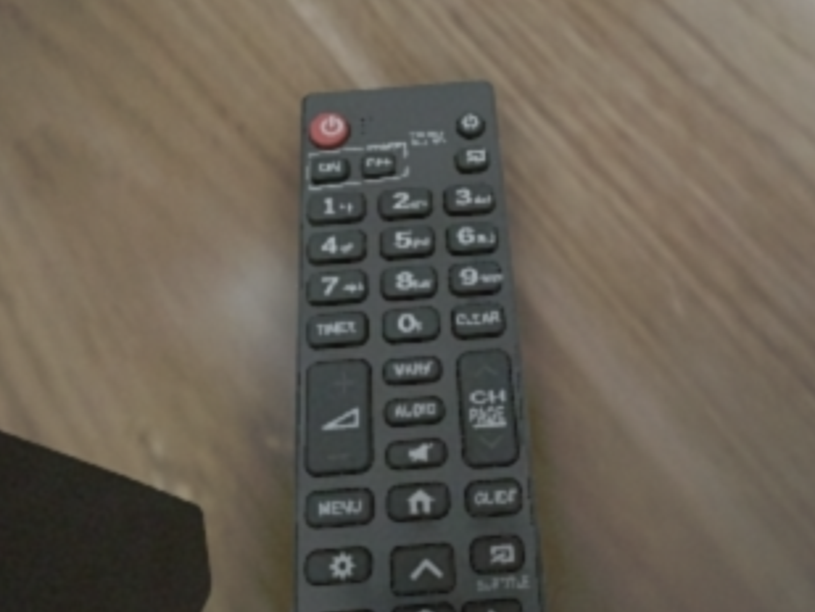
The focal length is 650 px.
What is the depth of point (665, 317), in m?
0.141
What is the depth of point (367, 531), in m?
0.112
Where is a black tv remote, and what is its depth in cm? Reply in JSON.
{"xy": [460, 602], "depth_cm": 10.8}
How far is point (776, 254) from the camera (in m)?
0.145
